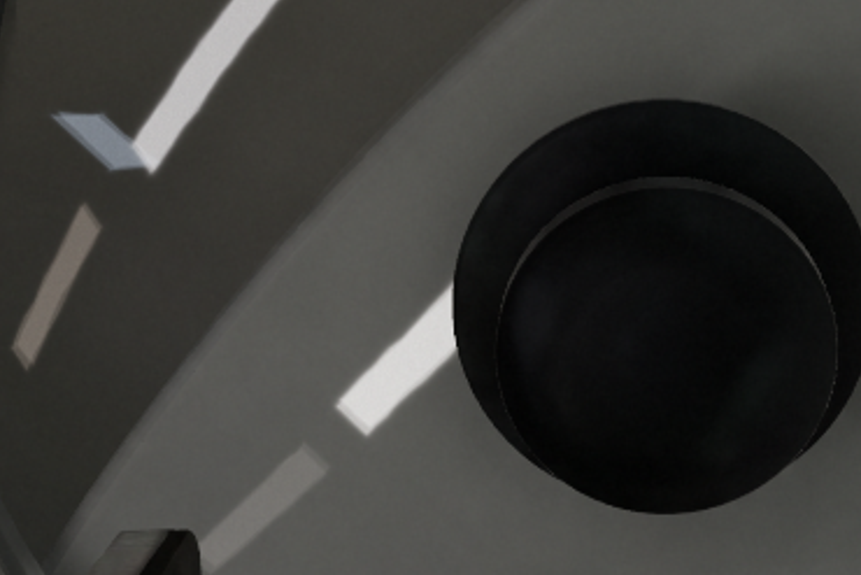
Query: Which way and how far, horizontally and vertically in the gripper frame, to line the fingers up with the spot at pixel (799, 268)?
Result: Right 2.1 cm / up 1.7 cm
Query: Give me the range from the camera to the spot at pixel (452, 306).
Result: Roughly 24.0 cm
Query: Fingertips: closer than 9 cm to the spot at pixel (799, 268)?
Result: Yes
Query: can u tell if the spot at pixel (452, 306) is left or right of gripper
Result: Left
